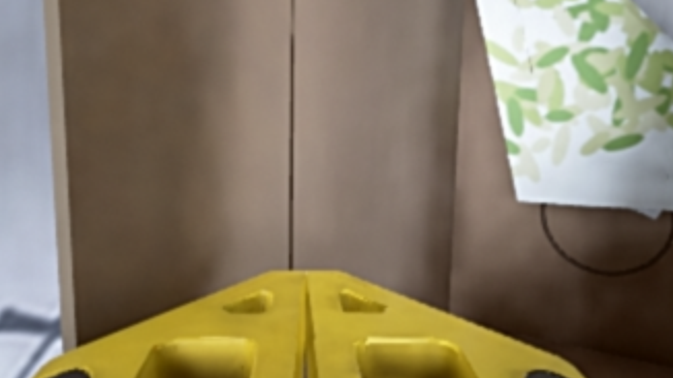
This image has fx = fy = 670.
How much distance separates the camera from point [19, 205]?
0.16 meters
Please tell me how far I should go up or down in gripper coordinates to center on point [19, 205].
Down 0.03 meters
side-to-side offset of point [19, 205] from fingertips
Left 0.07 meters
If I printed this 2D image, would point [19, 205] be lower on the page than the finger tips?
No
